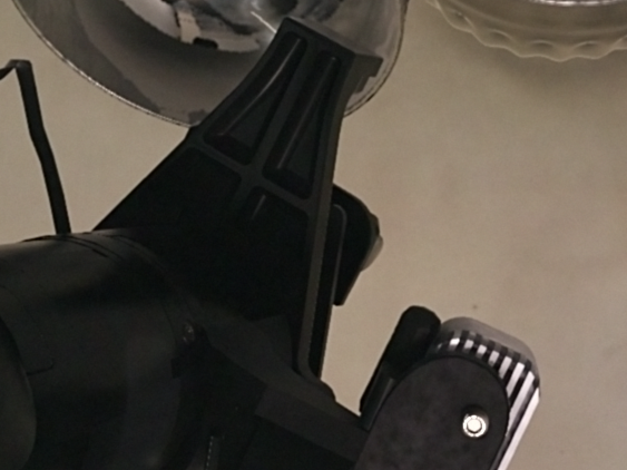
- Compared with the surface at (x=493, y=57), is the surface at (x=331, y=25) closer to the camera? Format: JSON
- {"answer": true}
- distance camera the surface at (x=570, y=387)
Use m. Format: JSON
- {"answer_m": 0.70}
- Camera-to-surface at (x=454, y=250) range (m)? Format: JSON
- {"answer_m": 0.74}
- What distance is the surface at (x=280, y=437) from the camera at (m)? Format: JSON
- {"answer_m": 0.41}
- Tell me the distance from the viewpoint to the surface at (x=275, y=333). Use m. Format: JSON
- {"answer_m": 0.45}
